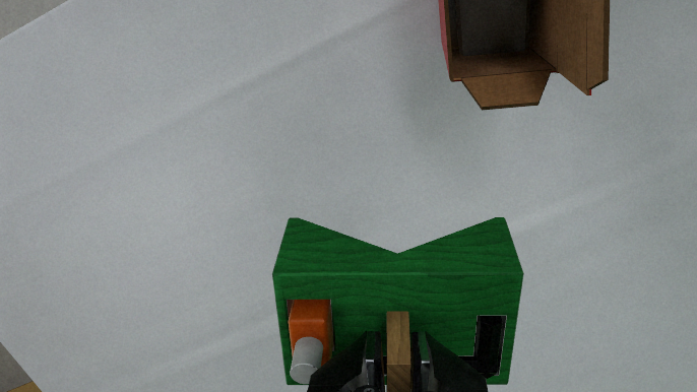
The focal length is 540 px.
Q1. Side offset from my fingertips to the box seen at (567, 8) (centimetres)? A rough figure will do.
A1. 9 cm right

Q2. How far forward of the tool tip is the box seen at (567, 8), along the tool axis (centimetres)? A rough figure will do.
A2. about 12 cm

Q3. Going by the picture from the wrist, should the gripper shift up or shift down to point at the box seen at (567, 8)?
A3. up

